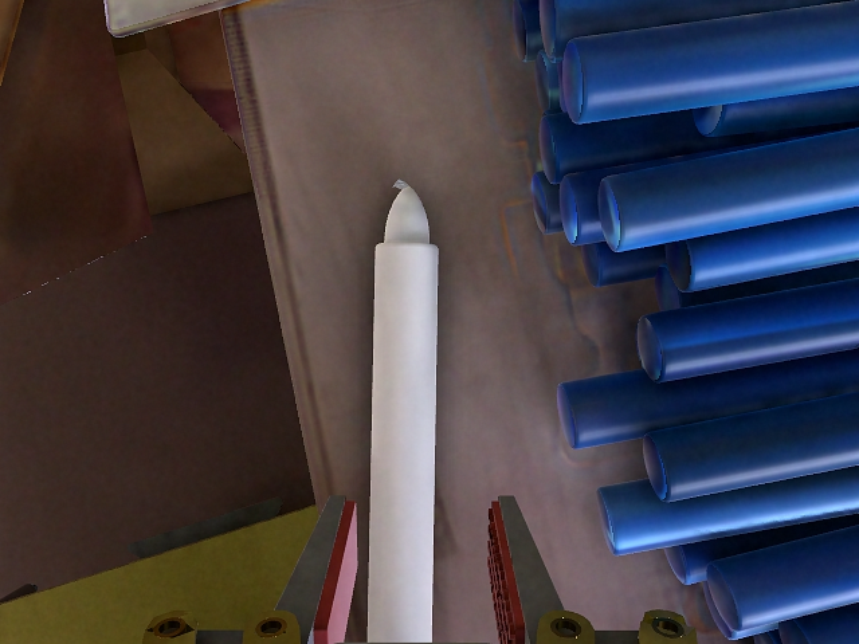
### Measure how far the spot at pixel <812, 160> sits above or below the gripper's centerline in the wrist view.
up 10.6 centimetres

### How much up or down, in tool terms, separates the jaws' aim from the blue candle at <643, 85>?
up 12.5 centimetres

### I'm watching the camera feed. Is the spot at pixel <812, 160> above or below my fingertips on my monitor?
above

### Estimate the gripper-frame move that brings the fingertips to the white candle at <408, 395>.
left 0.5 centimetres; up 2.6 centimetres; forward 4.9 centimetres

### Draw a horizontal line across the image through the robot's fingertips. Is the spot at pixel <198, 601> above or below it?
below

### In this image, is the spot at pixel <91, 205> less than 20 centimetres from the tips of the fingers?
no

